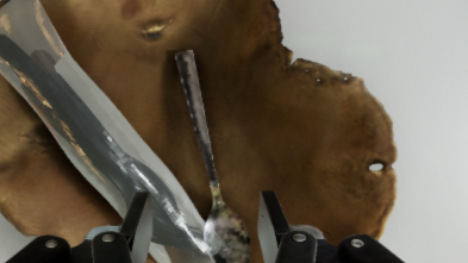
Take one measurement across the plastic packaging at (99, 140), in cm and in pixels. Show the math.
Real size ≈ 4.2 cm
Endpoints: (72, 163), (126, 119)
Size in pixels = sqrt((126 - 72)^2 + (163 - 119)^2) = 70 px
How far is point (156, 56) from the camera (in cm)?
24.5
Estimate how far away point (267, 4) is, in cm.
21.8
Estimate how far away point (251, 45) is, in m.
0.229
